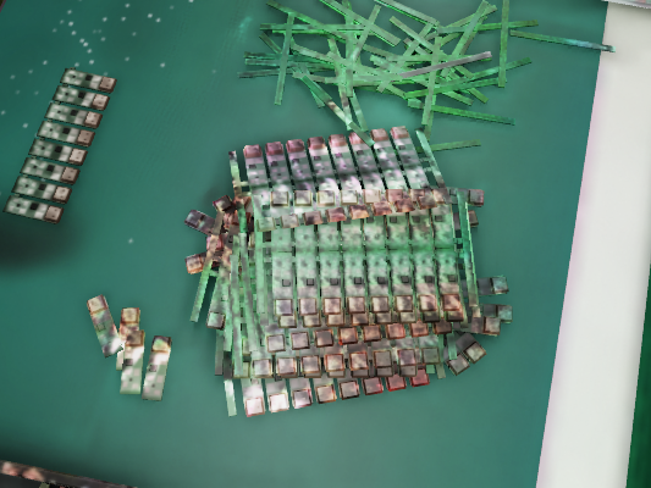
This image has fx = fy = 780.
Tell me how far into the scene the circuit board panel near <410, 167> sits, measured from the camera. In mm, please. 419 mm
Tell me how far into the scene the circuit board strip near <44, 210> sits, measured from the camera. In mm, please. 426 mm
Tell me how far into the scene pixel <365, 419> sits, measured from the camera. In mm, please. 385 mm
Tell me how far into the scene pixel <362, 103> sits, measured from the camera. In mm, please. 450 mm
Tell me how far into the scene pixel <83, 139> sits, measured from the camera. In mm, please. 440 mm
